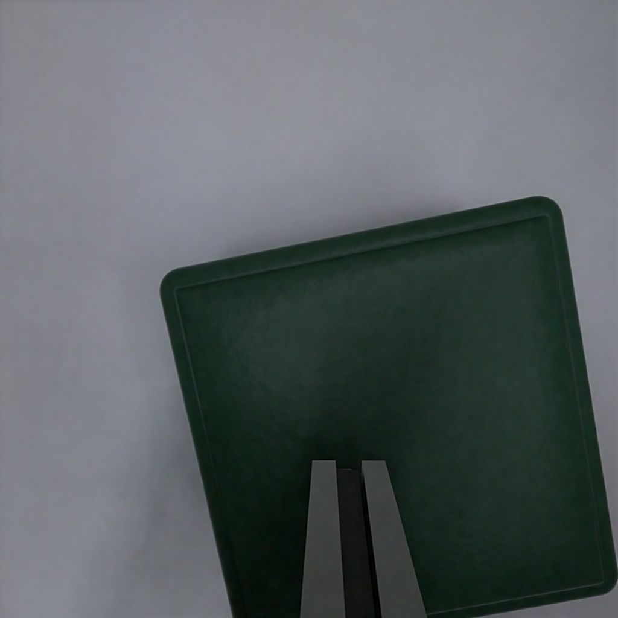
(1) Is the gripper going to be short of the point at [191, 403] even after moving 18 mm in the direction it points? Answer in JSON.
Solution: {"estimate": true}
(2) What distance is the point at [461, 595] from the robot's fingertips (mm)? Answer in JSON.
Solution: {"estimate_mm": 67}
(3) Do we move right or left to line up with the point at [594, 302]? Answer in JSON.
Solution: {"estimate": "right"}
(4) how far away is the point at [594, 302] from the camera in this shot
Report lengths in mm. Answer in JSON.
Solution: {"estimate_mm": 217}
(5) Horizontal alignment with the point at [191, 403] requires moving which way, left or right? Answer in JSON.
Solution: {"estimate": "left"}
